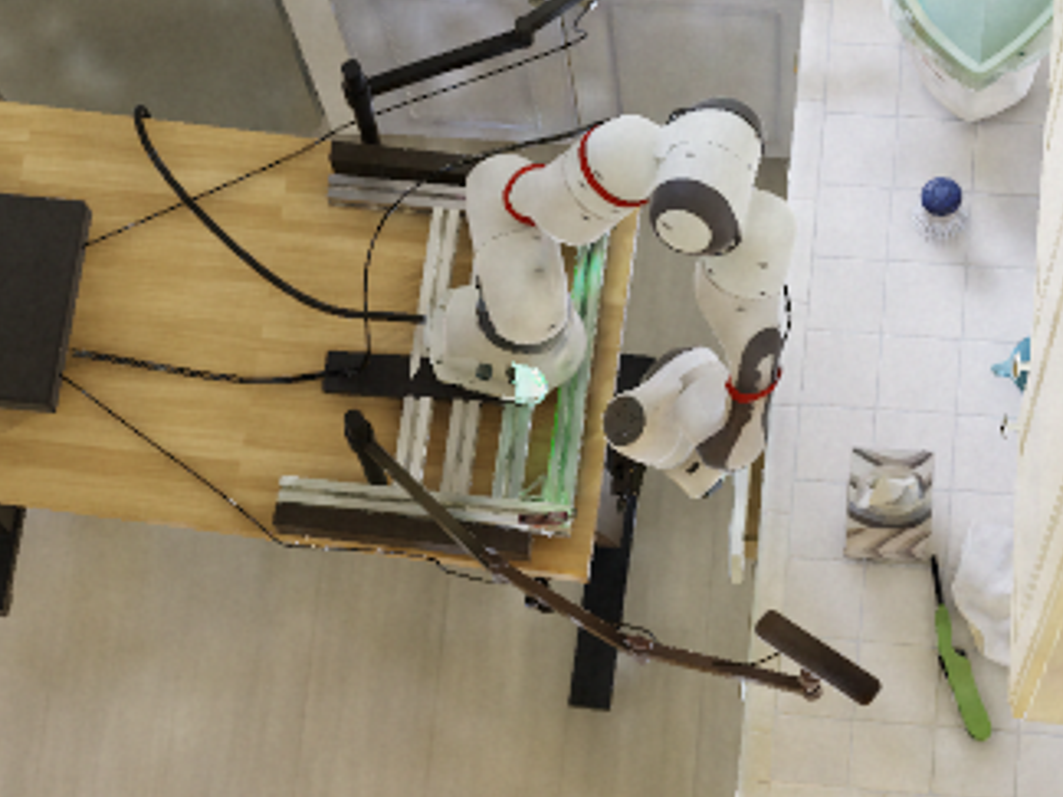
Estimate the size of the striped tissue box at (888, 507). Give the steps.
Actual size: about 15.2 cm
Edges: (885, 557), (892, 449)
Size in the image = sqrt((892 - 885)^2 + (557 - 449)^2) = 108 px
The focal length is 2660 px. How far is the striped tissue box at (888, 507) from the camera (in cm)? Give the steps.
Distance from the camera = focal length * actual size / size in the image = 2660 * 15.2 / 108 = 374.4 cm
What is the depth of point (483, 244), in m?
3.446
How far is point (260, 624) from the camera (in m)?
4.672
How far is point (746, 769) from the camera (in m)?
3.585
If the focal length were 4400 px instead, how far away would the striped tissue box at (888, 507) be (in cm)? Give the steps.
Distance from the camera = focal length * actual size / size in the image = 4400 * 15.2 / 108 = 619.3 cm
